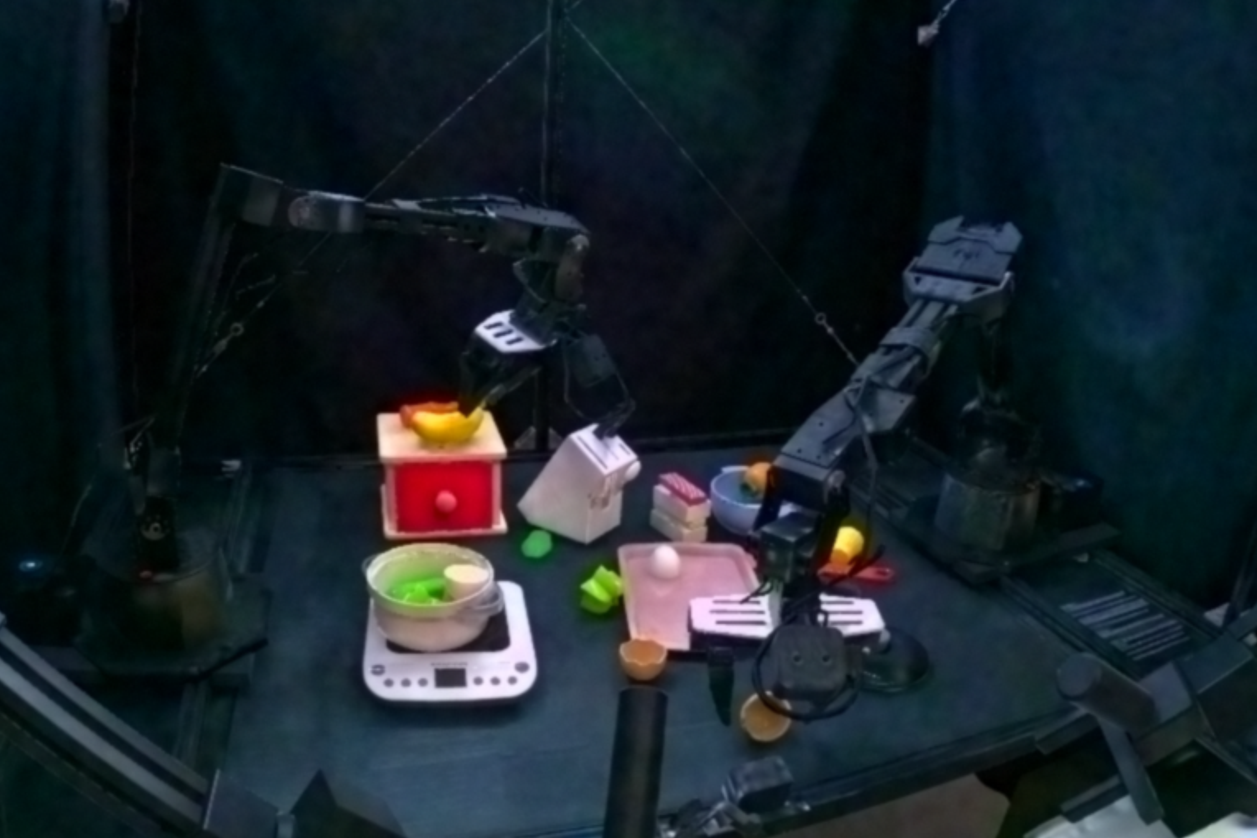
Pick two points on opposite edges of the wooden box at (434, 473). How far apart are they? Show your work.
True span ≈ 13.7 cm
Edges: (385, 476), (500, 471)
Span in the image = √((500 − 385)² + (476 − 471)²) = 115 px
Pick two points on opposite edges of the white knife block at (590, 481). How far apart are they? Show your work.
True span ≈ 13.9 cm
Edges: (554, 532), (621, 441)
Span in the image = √((621 − 554)² + (532 − 441)²) = 113 px
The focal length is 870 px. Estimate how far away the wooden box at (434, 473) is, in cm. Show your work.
Distance from the camera = focal length × true span / span in the image = 870 × 13.7 / 115 = 103.6 cm
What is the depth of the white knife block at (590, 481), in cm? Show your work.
Distance from the camera = focal length × true span / span in the image = 870 × 13.9 / 113 = 107.0 cm
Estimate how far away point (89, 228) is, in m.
0.928
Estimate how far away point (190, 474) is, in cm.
111.9
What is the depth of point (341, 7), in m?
1.076
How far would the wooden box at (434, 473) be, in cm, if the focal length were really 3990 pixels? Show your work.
Distance from the camera = focal length × true span / span in the image = 3990 × 13.7 / 115 = 475.3 cm
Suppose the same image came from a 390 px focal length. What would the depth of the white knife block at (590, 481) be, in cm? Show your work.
Distance from the camera = focal length × true span / span in the image = 390 × 13.9 / 113 = 48.0 cm
